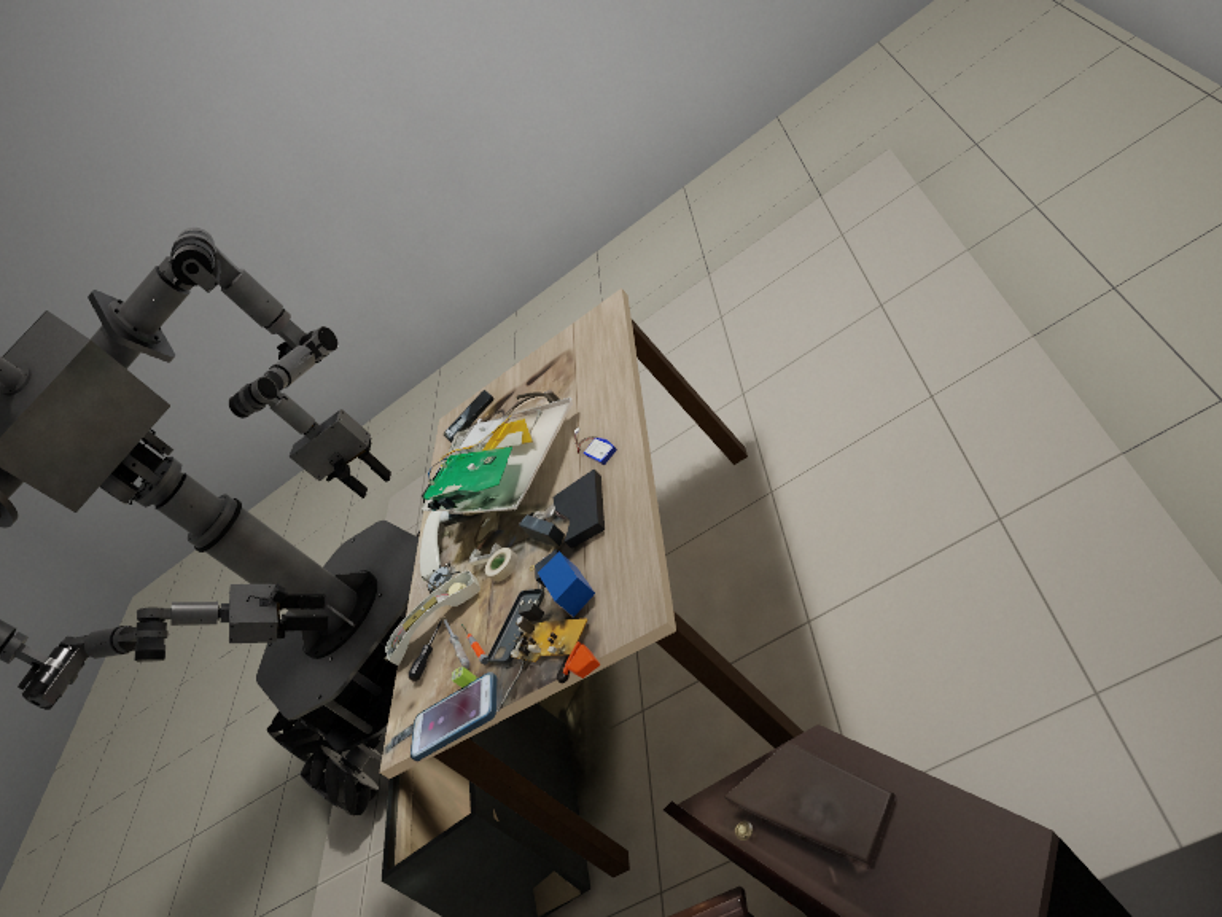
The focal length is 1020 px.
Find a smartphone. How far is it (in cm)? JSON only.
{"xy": [435, 736], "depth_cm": 159.0}
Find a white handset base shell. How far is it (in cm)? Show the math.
Location: (411, 621)
Endpoints: (386, 654), (473, 574)
Size in pixels = sqrt((473 - 386)^2 + (654 - 574)^2) = 118 px
Physical size ≈ 21.3 cm
Depth = focal length * physical size / size in pixels = 1020 * 21.3 / 118 = 184.1 cm
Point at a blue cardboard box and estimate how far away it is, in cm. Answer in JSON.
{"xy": [562, 581], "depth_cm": 157.6}
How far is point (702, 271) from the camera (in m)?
3.195
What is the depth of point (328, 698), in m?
2.322
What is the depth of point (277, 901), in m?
2.515
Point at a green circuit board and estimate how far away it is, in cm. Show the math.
Location: (460, 481)
Endpoints: (423, 498), (512, 450)
Size in pixels = sqrt((512 - 423)^2 + (498 - 450)^2) = 101 px
Physical size ≈ 18.6 cm
Depth = focal length * physical size / size in pixels = 1020 * 18.6 / 101 = 187.8 cm
